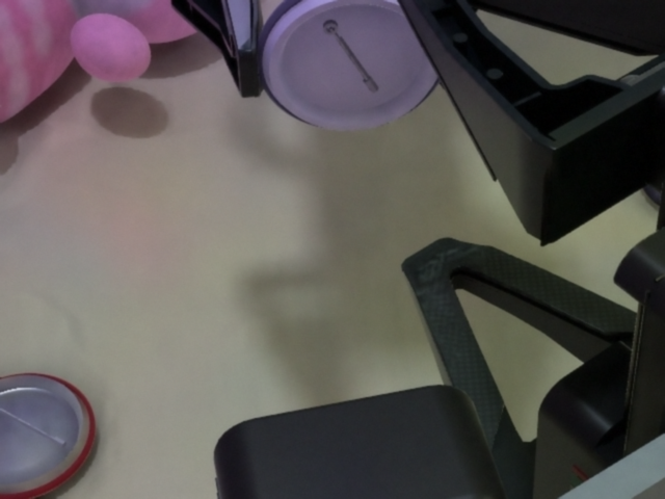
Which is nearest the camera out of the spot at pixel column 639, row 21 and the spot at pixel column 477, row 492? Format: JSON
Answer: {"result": "spot at pixel column 477, row 492"}
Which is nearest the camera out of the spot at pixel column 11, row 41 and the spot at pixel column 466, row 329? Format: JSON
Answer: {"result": "spot at pixel column 466, row 329"}
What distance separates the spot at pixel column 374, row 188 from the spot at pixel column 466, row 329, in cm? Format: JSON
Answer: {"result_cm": 22.7}
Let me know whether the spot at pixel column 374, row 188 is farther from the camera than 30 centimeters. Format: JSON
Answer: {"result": true}
